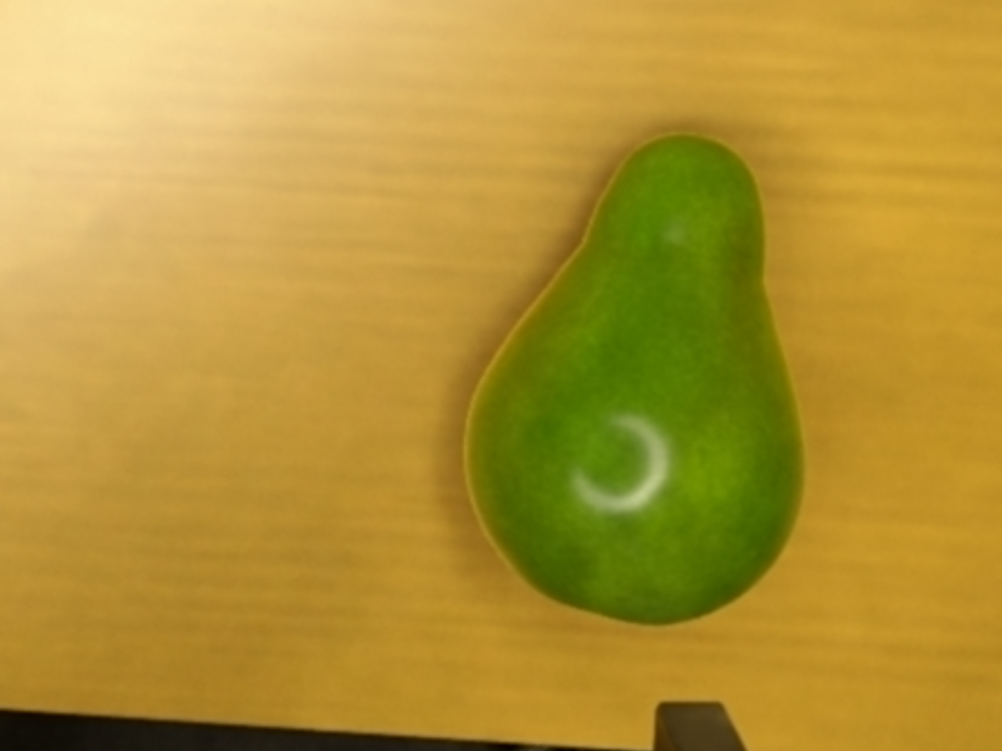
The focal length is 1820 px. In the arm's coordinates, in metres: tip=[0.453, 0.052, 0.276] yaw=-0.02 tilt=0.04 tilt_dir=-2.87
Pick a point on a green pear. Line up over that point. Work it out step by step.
Green pear: pixel (691, 467)
Spot straight below the gripper: (278, 269)
Error right in the image ≈ 0.076 m
Error up in the image ≈ -0.018 m
Image right, in the arm's axes = (cos(yaw), sin(yaw)) = (cos(-0.02), sin(-0.02)) = (1.000, -0.020)
Image up, in the arm's axes = (-sin(yaw), cos(yaw)) = (0.020, 1.000)
Move = error right × image right + error up × image up = 0.076 × (1.000, -0.020) + (-0.018) × (0.020, 1.000) = (0.076, -0.020) m
New position = tip + move = (0.453, 0.052) + (0.076, -0.020) = (0.529, 0.032) m
Length of the move = √(0.076² + (-0.020)²) = 0.079 m
Lined up to begin with (within 0.02 m)? 0.079 ≥ 0.02, so no
